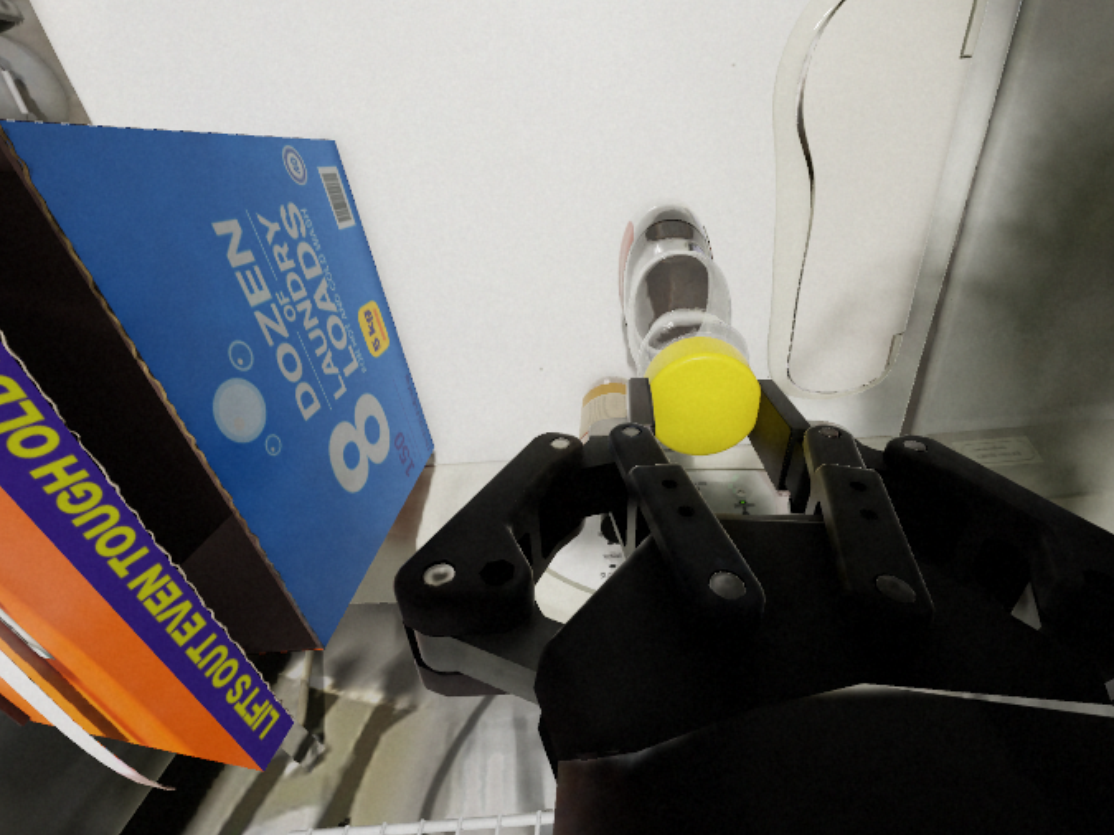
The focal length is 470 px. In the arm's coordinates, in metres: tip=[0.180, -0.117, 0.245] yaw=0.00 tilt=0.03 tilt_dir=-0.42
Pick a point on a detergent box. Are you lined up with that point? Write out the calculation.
Detergent box: pixel (131, 329)
Spot straight below the gripper: (652, 292)
Error right in the picture ≈ -0.228 m
Error up in the picture ≈ 0.015 m (measured parallel to the ground, though from here the point appears below the landing spot)
Picture right, in the arm's axes = (cos(yaw), sin(yaw)) = (cos(0.00), sin(0.00)) = (1.000, 0.000)
Picture up, in the arm's axes = (-sin(yaw), cos(yaw)) = (0.000, 1.000)
Move = error right · picture right + error up · picture up = -0.228 · (1.000, 0.000) + 0.015 · (0.000, 1.000) = (-0.228, 0.015) m
Target = tip + move = (0.180, -0.117) + (-0.228, 0.015) = (-0.048, -0.102) m
Length of the move = √((-0.228)² + 0.015²) = 0.228 m
Lined up (within 0.02 m)? 0.228 ≥ 0.02, so no
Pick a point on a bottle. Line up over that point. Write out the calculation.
Bottle: pixel (697, 301)
Spot straight below the gripper: (652, 292)
Error right in the picture ≈ 0.008 m
Error up in the picture ≈ 0.021 m
Picture right, in the arm's axes = (cos(yaw), sin(yaw)) = (cos(0.00), sin(0.00)) = (1.000, 0.000)
Picture up, in the arm's axes = (-sin(yaw), cos(yaw)) = (0.000, 1.000)
Move = error right · picture right + error up · picture up = 0.008 · (1.000, 0.000) + 0.021 · (0.000, 1.000) = (0.008, 0.021) m
Target = tip + move = (0.180, -0.117) + (0.008, 0.021) = (0.188, -0.096) m
Length of the move = √(0.008² + 0.021²) = 0.022 m
Lined up already (within 0.02 m)? 0.022 ≥ 0.02, so no
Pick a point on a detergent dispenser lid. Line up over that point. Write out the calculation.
Detergent dispenser lid: pixel (865, 185)
Spot straight below the gripper: (652, 292)
Error right in the picture ≈ 0.172 m
Error up in the picture ≈ 0.056 m
Picture right, in the arm's axes = (cos(yaw), sin(yaw)) = (cos(0.00), sin(0.00)) = (1.000, 0.000)
Picture up, in the arm's axes = (-sin(yaw), cos(yaw)) = (0.000, 1.000)
Move = error right · picture right + error up · picture up = 0.172 · (1.000, 0.000) + 0.056 · (0.000, 1.000) = (0.172, 0.056) m
Target = tip + move = (0.180, -0.117) + (0.172, 0.056) = (0.352, -0.061) m
Length of the move = √(0.172² + 0.056²) = 0.181 m
Lined up already (within 0.02 m)? 0.181 ≥ 0.02, so no
